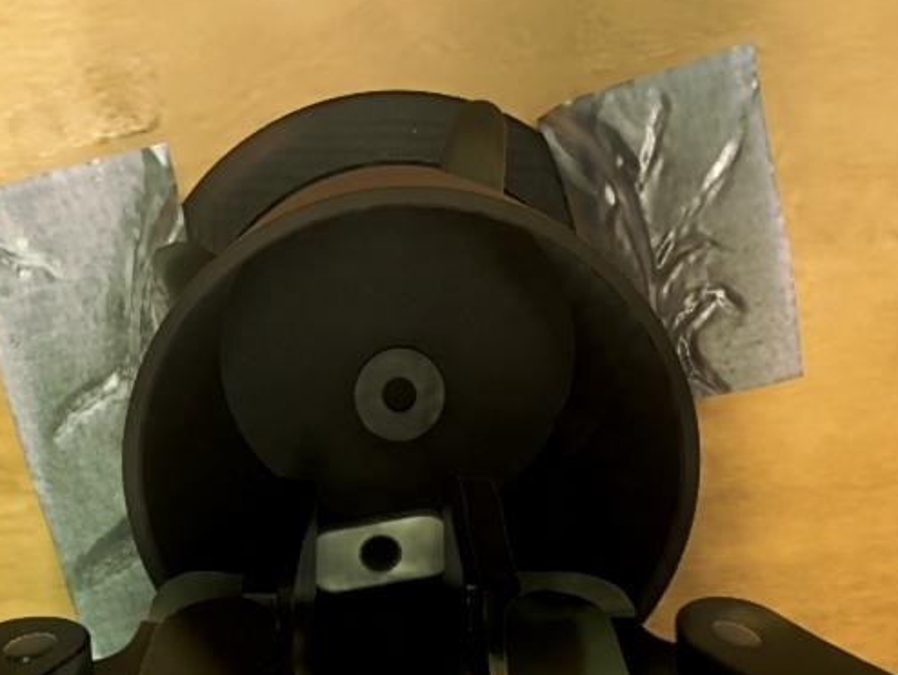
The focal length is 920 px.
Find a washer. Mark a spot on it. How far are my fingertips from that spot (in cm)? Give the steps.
Where the fingertips would meet: pixel (380, 535), depth: about 14.3 cm
Washer: pixel (371, 386), depth: about 18.7 cm
Forward = object depth - fingertip depth = 18.7 - 14.3 = 4.4 cm
Right of the fingertips: about -0.1 cm
Down from the fingertips: about -1.7 cm
Total distance = sqrt(forward^2 + right^2 + down^2) = sqrt(4.4^2 + (-0.1)^2 + (-1.7)^2) = 4.7 cm
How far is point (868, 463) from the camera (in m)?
0.197
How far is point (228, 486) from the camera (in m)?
0.168
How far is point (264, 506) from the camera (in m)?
0.177
